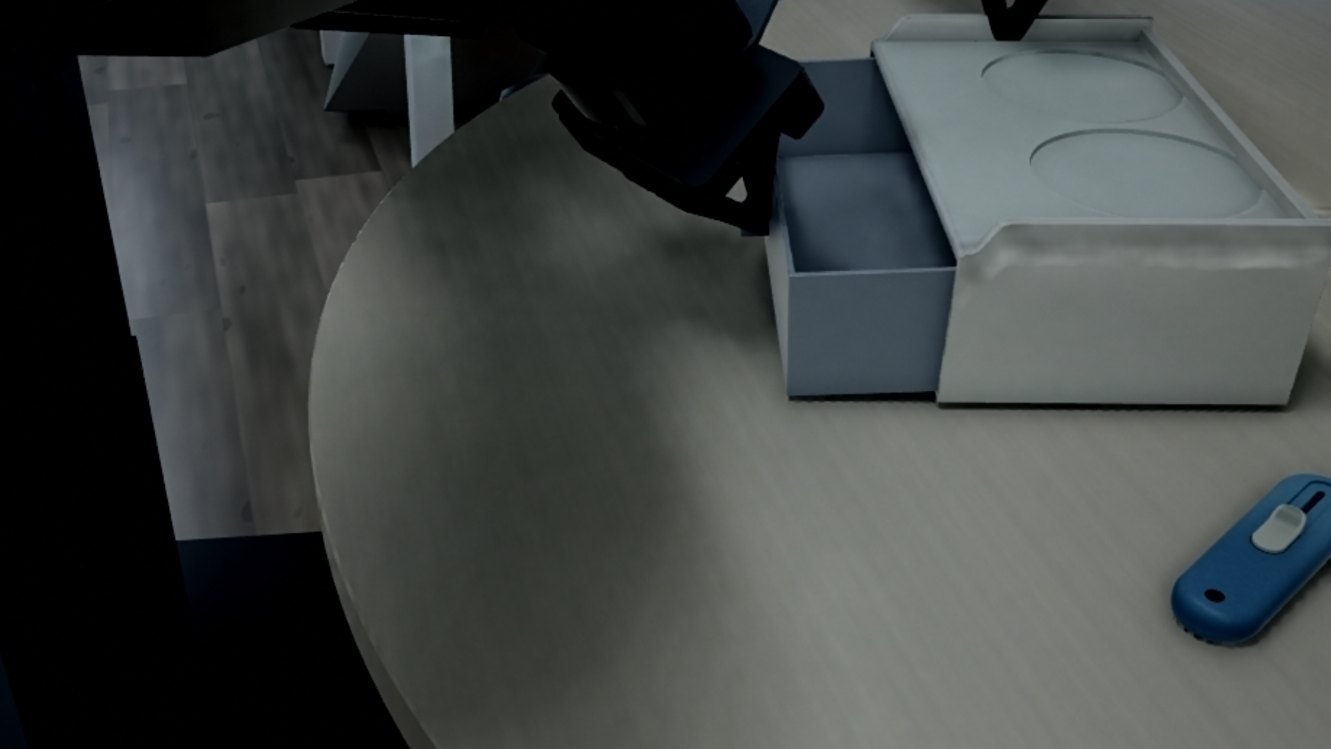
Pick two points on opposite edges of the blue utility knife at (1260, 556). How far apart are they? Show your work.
Actual size ≈ 3.1 cm
Edge pixels: (1231, 527), (1296, 592)
Size in the image = √((1296 - 1231)² + (592 - 527)²) = 92 px
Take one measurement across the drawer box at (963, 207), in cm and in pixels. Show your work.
Actual size ≈ 25.9 cm
Edge pixels: (772, 206), (1311, 210)
Size in the image = √((1311 - 772)² + (210 - 206)²) = 539 px
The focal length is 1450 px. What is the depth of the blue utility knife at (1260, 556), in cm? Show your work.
Depth = focal length · actual size / size in the image = 1450 · 3.1 / 92 = 48.9 cm
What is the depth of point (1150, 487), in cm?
55.7
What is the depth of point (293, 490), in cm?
175.9
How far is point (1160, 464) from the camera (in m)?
0.570
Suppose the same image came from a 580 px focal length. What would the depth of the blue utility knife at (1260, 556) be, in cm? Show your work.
Depth = focal length · actual size / size in the image = 580 · 3.1 / 92 = 19.5 cm
